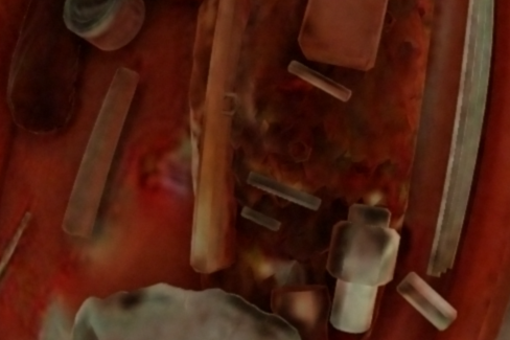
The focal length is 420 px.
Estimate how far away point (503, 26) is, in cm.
12.9
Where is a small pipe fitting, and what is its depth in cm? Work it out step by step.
Position in the image: (364, 247)
Opposite edges: (349, 331), (371, 206)
Apparent size = sqrt((371 - 349)^2 + (331 - 206)^2) = 127 px
Real size: about 3.5 cm
Depth = focal length * real size / apparent size = 420 * 3.5 / 127 = 11.6 cm
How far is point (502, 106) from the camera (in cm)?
12.4
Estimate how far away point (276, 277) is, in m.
0.129
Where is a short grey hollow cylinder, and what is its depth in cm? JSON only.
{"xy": [101, 19], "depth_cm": 13.9}
